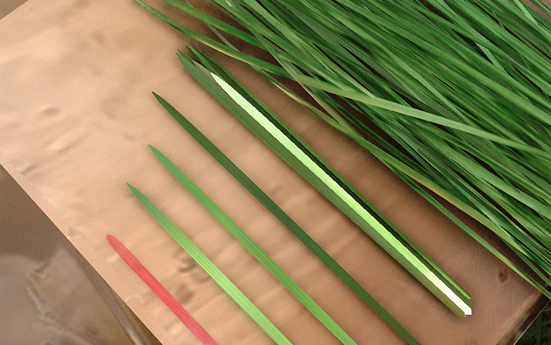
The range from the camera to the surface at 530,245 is 308 millimeters.
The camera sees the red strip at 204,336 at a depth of 298 millimeters.
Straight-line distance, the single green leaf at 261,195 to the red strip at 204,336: 85 millimeters.
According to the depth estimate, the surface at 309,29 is 338 millimeters from the camera.
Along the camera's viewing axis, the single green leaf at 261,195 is 325 millimeters out.
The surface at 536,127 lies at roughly 320 millimeters from the camera.
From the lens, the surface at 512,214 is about 302 millimeters away.
